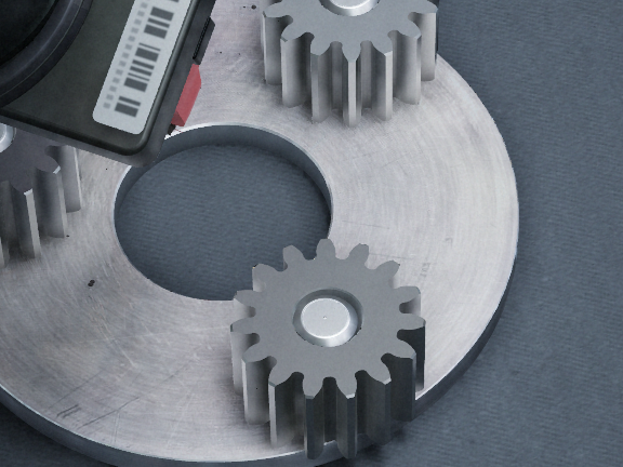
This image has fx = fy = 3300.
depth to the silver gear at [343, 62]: 30.0 inches
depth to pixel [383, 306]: 28.2 inches
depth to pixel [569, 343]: 29.5 inches
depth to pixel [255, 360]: 27.9 inches
